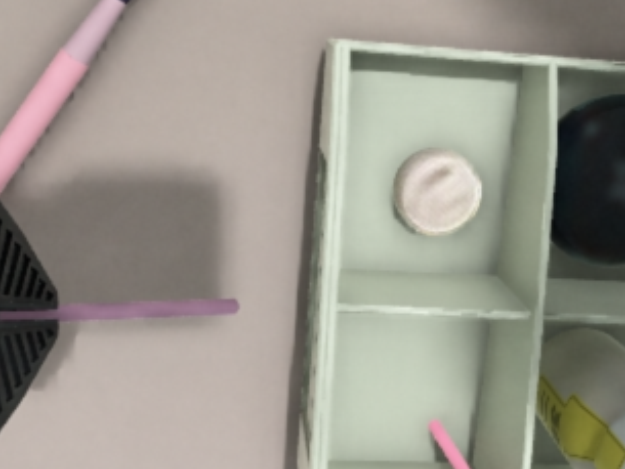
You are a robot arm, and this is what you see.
[request] Work out how far the small bottle at (605, 422) is from the camera's viewpoint. Reply in plain English.
[reply] Roughly 11.4 in from the viewpoint.
[request] I'd like the distance from the camera to the thick pink brush at (39, 103). Reply in plain English.
[reply] 11.9 in.
[request] Need depth of the long thin pink brush at (445, 447) from the camera. Reply in plain English.
[reply] The camera is 13.2 in from the long thin pink brush at (445, 447).
[request] Please give distance of the small bottle at (605, 422) from the thick pink brush at (39, 103). Reply in plain English.
[reply] It's about 8.7 in.
